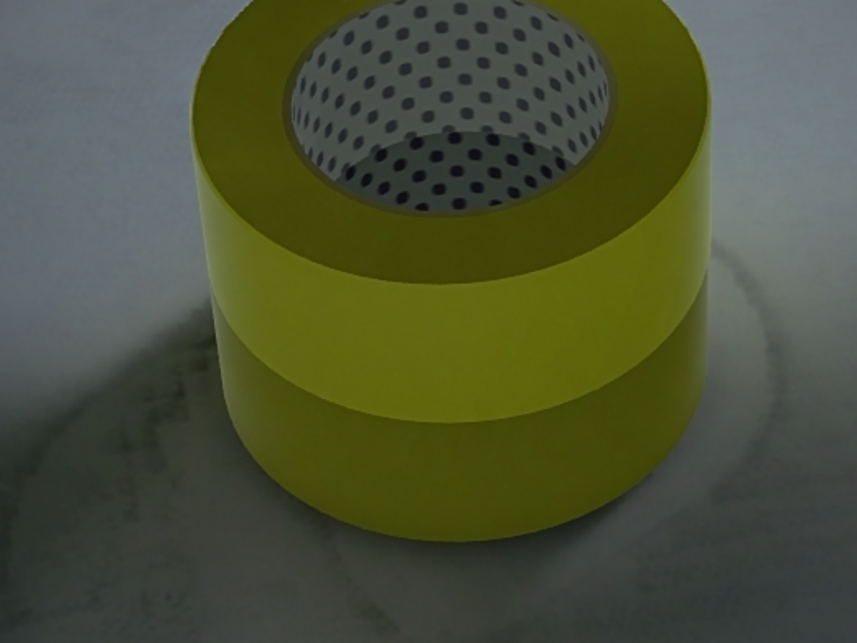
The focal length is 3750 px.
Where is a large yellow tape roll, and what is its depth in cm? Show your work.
Location: (475, 304)
Opposite edges: (196, 177), (711, 177)
Span in pixels = 711 - 196 = 515 px
True span ≈ 12.1 cm
Depth = focal length * true span / span in pixels = 3750 * 12.1 / 515 = 88.1 cm
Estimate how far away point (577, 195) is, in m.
0.872
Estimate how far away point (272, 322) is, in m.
0.884
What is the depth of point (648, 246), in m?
0.872
